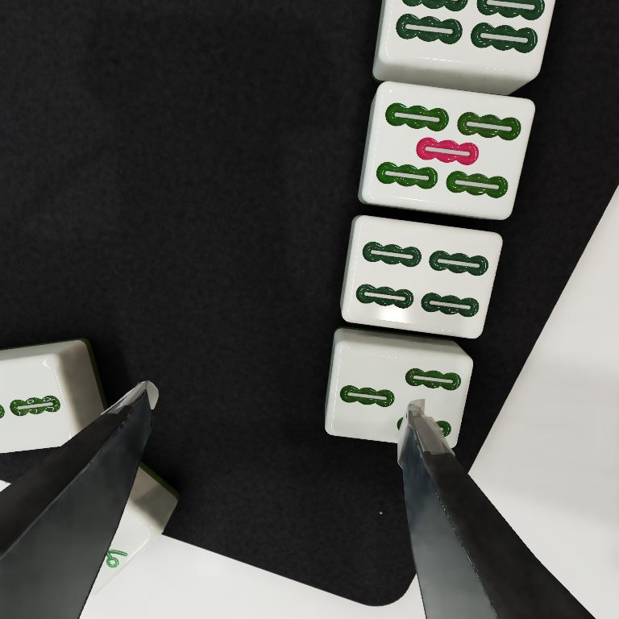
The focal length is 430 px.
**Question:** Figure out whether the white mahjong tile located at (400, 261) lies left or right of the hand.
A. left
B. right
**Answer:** B

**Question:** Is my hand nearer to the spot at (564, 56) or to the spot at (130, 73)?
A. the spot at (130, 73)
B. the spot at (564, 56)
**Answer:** A

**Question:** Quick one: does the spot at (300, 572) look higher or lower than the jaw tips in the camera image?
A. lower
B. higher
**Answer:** A

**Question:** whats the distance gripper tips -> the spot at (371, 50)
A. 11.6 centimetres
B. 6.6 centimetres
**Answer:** A

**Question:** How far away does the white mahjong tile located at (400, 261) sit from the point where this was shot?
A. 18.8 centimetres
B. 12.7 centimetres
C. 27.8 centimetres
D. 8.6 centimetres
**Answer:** B

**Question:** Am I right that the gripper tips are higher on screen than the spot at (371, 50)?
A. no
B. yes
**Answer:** A

